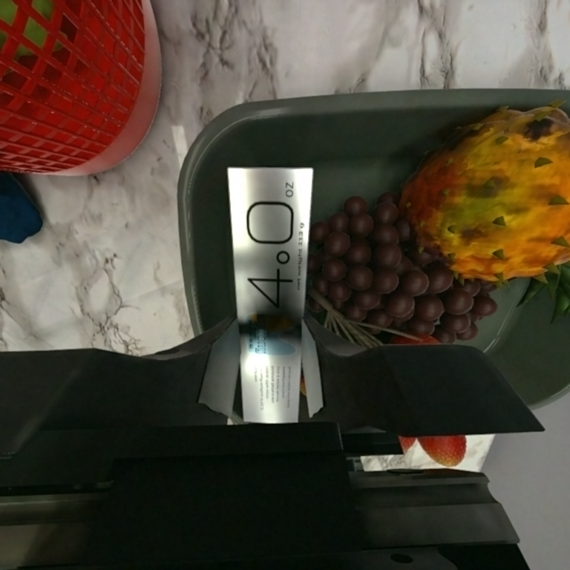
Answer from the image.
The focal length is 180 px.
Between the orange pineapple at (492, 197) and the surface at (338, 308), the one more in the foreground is the orange pineapple at (492, 197).
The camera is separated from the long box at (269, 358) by 135 mm.
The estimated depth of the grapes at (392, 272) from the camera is 131 mm.
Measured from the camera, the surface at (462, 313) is 141 mm away.
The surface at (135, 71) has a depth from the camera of 136 mm.
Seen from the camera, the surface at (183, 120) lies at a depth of 150 mm.
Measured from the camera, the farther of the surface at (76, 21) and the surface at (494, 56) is the surface at (494, 56).
